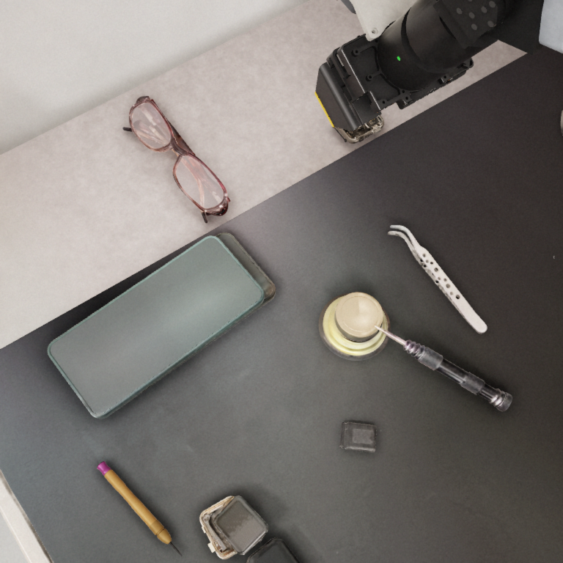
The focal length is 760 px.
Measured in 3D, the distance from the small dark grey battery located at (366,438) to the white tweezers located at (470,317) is 14.6 cm.
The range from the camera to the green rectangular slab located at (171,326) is 63.4 cm.
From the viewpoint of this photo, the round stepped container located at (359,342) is 63.8 cm away.
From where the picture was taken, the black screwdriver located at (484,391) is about 62.7 cm away.
